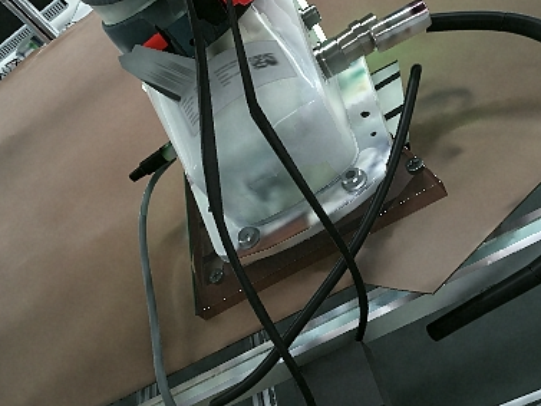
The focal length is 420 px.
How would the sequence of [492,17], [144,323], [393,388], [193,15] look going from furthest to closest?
[393,388], [144,323], [492,17], [193,15]

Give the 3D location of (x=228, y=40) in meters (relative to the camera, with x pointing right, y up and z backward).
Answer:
(-0.026, 0.100, -0.257)

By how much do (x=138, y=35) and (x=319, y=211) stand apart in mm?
159

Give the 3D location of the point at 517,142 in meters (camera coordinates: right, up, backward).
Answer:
(0.148, 0.036, -0.252)

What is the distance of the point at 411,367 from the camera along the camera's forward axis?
930 millimetres

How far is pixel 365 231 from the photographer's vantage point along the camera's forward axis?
250 millimetres

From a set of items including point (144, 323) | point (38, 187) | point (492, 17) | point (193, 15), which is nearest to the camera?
point (193, 15)

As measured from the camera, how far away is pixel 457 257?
9.14 inches

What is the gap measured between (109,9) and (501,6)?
0.29 meters

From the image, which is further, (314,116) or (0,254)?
(0,254)

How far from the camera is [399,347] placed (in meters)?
0.97

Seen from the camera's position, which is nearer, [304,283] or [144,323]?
[304,283]

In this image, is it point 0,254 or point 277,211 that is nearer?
point 277,211

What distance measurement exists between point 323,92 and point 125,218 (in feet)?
0.90

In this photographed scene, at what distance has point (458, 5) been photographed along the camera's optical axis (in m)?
0.36

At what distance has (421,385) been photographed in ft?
2.95

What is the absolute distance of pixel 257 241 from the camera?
0.28m

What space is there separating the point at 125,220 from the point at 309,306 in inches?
10.15

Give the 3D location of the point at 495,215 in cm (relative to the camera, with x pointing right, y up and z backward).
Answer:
(12.5, -0.7, -23.4)

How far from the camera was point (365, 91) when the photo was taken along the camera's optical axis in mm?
308

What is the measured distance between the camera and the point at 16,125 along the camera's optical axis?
2.948 ft

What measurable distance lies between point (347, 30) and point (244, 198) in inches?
5.07

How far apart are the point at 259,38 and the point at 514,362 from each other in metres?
0.86
